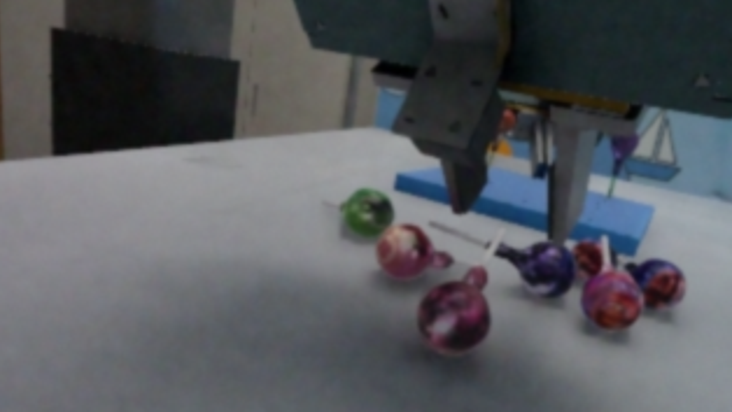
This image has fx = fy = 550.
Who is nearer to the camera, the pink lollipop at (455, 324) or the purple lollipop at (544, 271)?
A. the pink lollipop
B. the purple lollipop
A. the pink lollipop
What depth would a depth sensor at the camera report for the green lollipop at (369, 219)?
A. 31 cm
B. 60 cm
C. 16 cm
A. 31 cm
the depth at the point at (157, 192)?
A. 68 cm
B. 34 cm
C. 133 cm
B. 34 cm
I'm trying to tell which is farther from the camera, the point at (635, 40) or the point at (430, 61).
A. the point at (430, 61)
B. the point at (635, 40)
A. the point at (430, 61)
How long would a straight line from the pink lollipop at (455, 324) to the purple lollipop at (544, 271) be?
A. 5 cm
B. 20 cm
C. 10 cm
C. 10 cm
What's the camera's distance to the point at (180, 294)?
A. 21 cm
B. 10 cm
A. 21 cm
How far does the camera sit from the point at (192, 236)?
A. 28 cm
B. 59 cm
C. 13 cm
A. 28 cm
